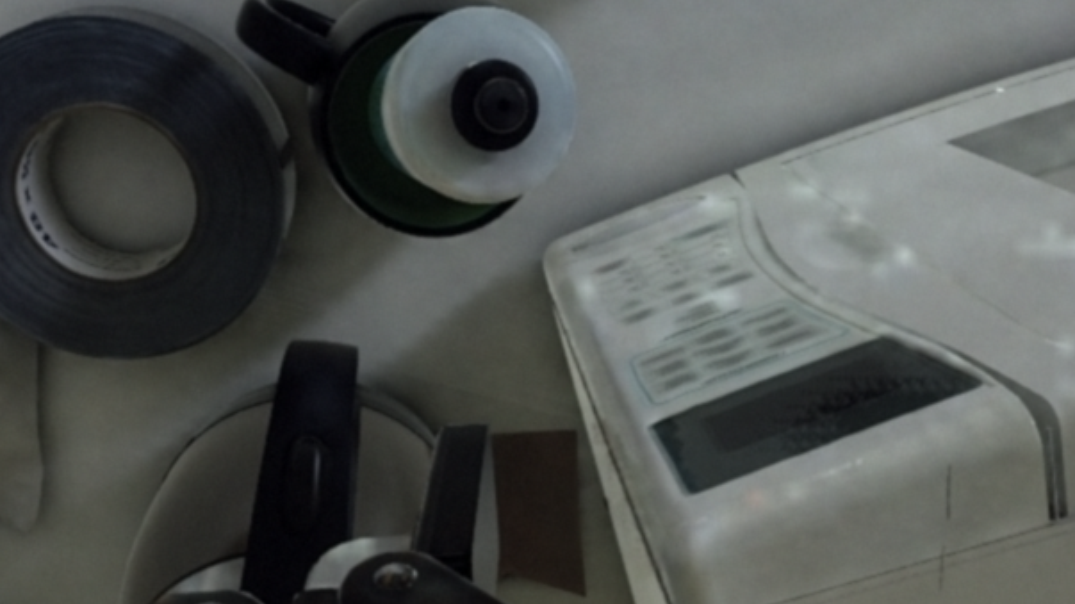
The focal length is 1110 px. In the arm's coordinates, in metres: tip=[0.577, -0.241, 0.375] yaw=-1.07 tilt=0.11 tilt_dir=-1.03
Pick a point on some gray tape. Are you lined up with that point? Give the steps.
Gray tape: at (184, 280)
Going straight down, the gripper lands at: (548, 123)
Gap right in the picture ~ -0.165 m
Gap up in the picture ~ -0.068 m
Picture right, in the arm's axes = (cos(yaw), sin(yaw)) = (cos(-1.07), sin(-1.07)) = (0.480, -0.877)
Picture up, in the arm's axes = (-sin(yaw), cos(yaw)) = (0.877, 0.480)
Move = gap right * picture right + gap up * picture up = -0.165 * (0.480, -0.877) + (-0.068) * (0.877, 0.480) = (-0.139, 0.112) m
Target = tip + move = (0.577, -0.241) + (-0.139, 0.112) = (0.438, -0.129) m
Distance to move = sqrt((-0.139)**2 + 0.112**2) = 0.179 m
Lined up (within 0.02 m)? 0.179 >= 0.02, so no
